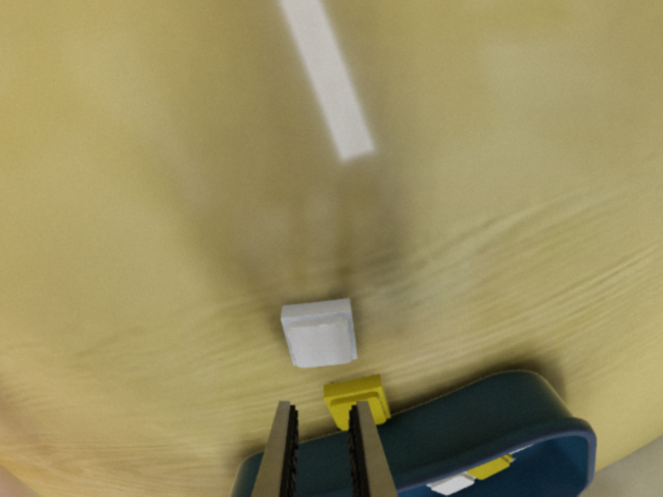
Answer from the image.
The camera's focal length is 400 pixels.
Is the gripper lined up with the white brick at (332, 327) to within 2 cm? no
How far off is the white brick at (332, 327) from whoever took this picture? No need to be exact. It's 17 cm away.
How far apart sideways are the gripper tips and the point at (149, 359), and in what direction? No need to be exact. For the point at (149, 359): 10 cm left.
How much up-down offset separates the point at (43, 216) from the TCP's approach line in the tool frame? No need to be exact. A correction of 8 cm up.
